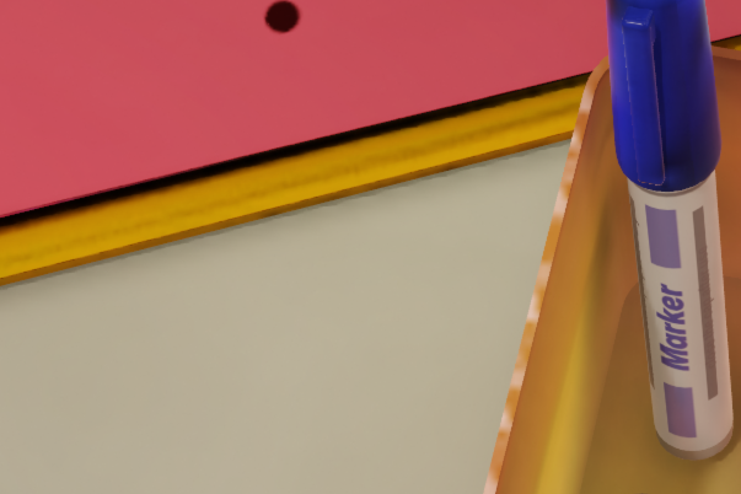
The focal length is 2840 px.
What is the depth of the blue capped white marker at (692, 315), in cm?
52.0
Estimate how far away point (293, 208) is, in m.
0.559
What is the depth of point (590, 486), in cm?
53.3
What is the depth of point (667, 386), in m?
0.512
